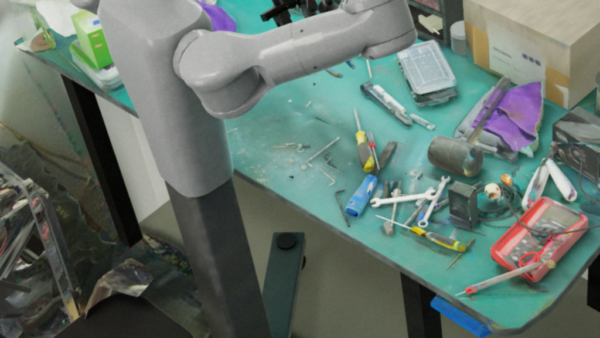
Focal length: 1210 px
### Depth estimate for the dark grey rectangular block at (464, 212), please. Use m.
2.29 meters

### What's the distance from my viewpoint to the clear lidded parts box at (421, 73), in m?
2.60 meters

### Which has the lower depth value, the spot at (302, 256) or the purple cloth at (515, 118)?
the purple cloth at (515, 118)

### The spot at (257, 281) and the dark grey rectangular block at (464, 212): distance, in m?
0.55 meters

